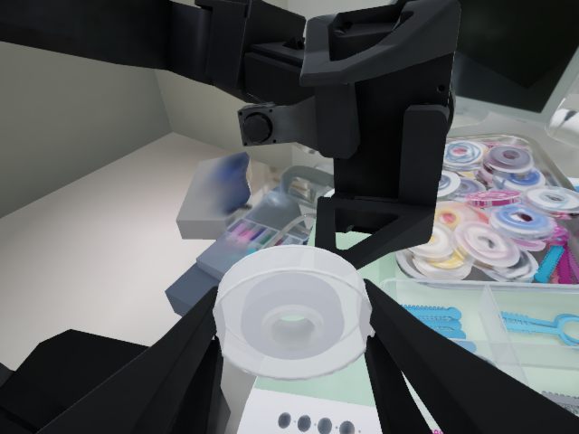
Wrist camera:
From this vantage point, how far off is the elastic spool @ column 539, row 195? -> 13.2 inches.
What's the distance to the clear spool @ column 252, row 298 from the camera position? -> 3.5 inches.
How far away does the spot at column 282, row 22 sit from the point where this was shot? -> 14.1 inches.
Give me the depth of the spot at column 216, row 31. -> 14.8 inches.
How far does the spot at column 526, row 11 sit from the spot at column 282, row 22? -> 18.2 inches.
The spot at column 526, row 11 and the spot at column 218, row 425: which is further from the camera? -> The spot at column 218, row 425.
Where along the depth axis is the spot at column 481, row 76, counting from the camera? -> 26.7 inches.
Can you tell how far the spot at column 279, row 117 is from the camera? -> 8.6 inches.
